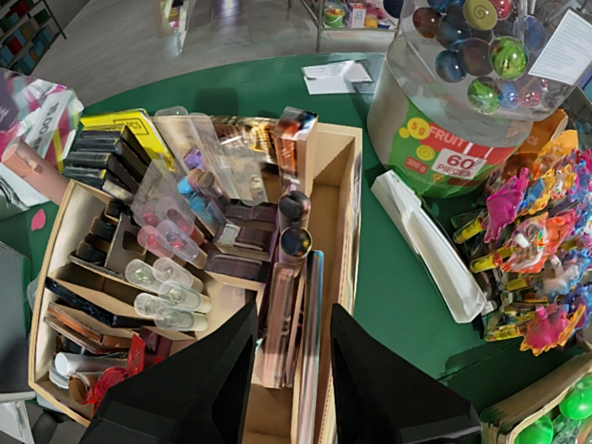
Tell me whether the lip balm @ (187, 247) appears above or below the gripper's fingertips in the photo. above
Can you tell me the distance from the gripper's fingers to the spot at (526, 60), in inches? ~8.0 in
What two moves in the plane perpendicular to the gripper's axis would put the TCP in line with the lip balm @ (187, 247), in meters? 0.085 m left, 0.016 m down
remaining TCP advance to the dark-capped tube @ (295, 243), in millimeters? ~47 mm
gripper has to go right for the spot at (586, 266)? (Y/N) Y
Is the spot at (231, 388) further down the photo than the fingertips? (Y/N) Y
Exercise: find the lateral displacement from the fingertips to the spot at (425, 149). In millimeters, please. 115 mm right
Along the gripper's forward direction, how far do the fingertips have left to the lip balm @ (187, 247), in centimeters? ~8.4 cm
